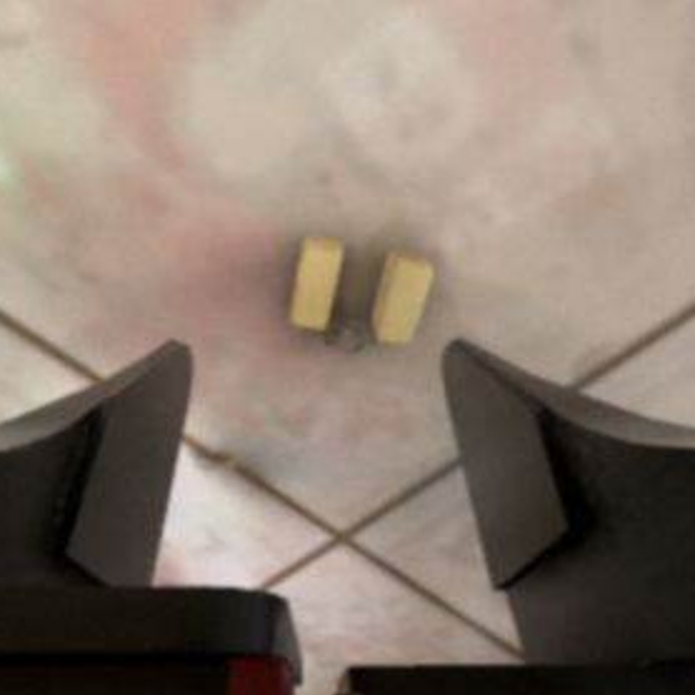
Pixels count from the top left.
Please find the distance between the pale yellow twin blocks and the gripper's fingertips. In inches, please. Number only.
1.1
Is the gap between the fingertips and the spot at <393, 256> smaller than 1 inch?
Nope.
